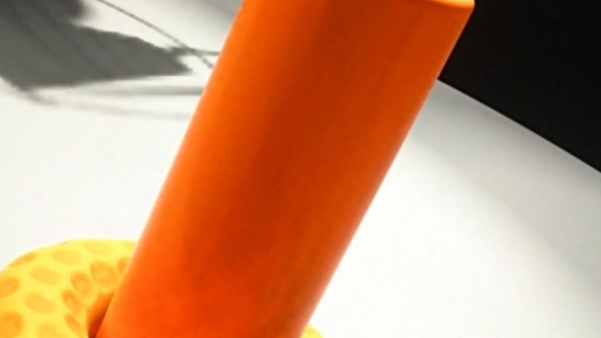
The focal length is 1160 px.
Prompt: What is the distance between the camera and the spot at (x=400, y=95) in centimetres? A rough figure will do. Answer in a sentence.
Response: The z-distance from the camera to the spot at (x=400, y=95) is 21 centimetres.

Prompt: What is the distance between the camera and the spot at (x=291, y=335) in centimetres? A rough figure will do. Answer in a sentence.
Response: The z-distance from the camera to the spot at (x=291, y=335) is 23 centimetres.

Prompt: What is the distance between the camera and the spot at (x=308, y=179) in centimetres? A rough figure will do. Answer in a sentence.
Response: The z-distance from the camera to the spot at (x=308, y=179) is 21 centimetres.

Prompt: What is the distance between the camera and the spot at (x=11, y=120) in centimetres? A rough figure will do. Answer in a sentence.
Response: The z-distance from the camera to the spot at (x=11, y=120) is 56 centimetres.

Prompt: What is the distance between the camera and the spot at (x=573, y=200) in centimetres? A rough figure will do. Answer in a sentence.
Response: The z-distance from the camera to the spot at (x=573, y=200) is 88 centimetres.

